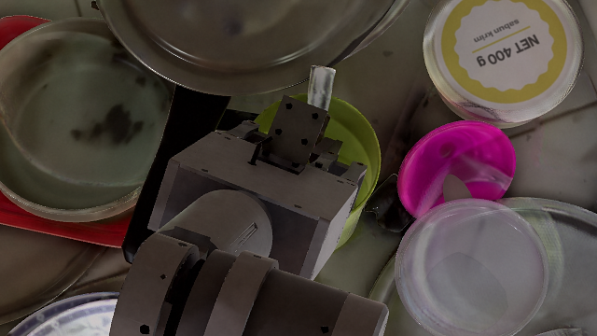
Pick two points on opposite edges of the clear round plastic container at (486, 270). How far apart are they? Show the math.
True span ≈ 10.8 cm
Edge pixels: (394, 266), (549, 266)
Apparent span = 549 - 394 = 155 px
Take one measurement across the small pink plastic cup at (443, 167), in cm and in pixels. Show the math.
True span ≈ 8.9 cm
Edge pixels: (397, 179), (514, 151)
Apparent span = sqrt((514 - 397)^2 + (179 - 151)^2) = 120 px
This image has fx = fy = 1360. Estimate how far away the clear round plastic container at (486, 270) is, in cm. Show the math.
Depth = focal length * true span / apparent span = 1360 * 10.8 / 155 = 94.8 cm
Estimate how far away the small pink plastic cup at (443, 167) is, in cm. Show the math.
Depth = focal length * true span / apparent span = 1360 * 8.9 / 120 = 100.9 cm
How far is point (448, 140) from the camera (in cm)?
101.1
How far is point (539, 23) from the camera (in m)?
1.00
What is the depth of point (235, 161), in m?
0.74
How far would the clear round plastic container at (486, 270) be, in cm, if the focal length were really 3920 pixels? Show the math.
Depth = focal length * true span / apparent span = 3920 * 10.8 / 155 = 273.1 cm
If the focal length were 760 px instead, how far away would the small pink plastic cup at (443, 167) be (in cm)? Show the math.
Depth = focal length * true span / apparent span = 760 * 8.9 / 120 = 56.4 cm
